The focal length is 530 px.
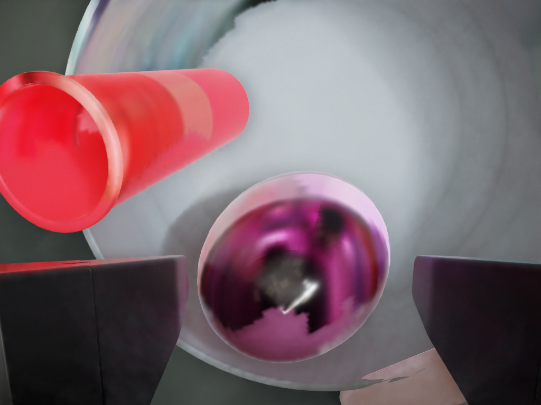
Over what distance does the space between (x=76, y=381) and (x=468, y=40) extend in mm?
134

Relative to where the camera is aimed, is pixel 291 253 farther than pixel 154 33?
No

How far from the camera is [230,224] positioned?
0.381 feet

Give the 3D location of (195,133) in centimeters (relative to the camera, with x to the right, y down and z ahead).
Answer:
(-1.7, -1.6, 12.0)

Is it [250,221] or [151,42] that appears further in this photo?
[151,42]

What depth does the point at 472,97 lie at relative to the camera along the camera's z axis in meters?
0.156

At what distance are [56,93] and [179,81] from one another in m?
0.028

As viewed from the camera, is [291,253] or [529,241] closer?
[291,253]

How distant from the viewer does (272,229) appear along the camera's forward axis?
4.19 inches

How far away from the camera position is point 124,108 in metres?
0.096

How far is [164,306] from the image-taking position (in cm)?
10.4

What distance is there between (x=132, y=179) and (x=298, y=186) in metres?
0.038

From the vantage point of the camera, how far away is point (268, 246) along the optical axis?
4.09 inches

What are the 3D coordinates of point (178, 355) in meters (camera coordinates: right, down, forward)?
(-0.032, 0.054, 0.188)

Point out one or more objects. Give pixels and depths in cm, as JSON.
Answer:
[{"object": "purple round toy", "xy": [308, 249], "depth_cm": 10.2}, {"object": "red cup", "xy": [101, 138], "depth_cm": 12.6}]

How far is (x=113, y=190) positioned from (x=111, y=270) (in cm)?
1.8

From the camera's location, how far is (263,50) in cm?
16.4

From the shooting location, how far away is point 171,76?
12.2 centimetres
